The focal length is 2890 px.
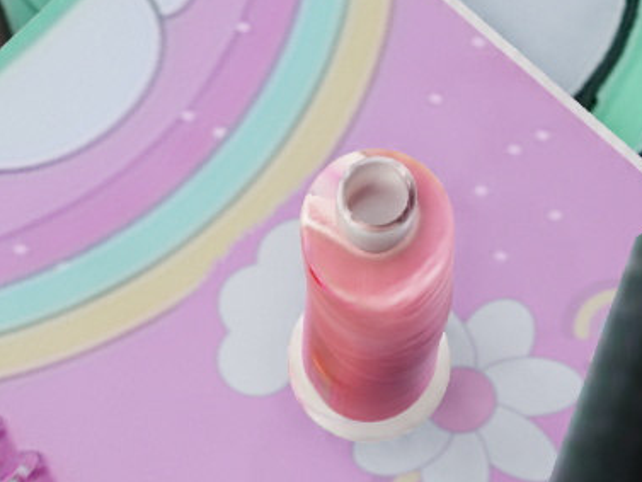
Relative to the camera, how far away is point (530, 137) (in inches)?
17.16

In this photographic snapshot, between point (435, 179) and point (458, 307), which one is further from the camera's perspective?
point (458, 307)

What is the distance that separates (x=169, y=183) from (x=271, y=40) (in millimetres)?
28

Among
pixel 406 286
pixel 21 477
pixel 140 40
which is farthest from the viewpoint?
pixel 140 40

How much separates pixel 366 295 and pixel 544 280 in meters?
0.065

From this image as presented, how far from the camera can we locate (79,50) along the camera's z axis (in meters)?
0.441

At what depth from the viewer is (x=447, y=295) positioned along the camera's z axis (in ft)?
1.250

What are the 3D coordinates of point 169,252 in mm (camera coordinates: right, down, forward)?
(-23, 2, 429)

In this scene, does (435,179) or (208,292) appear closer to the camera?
(435,179)

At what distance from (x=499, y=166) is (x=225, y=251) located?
1.70 inches

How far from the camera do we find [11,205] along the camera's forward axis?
0.432 meters

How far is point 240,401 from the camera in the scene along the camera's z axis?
421mm

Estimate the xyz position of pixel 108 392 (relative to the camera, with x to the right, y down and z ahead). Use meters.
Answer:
(-0.031, 0.022, 0.422)

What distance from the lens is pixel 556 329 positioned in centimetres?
42.5

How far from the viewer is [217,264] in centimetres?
42.9

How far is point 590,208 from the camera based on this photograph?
43.2 centimetres

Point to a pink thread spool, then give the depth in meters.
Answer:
(343, 348), 0.390 meters
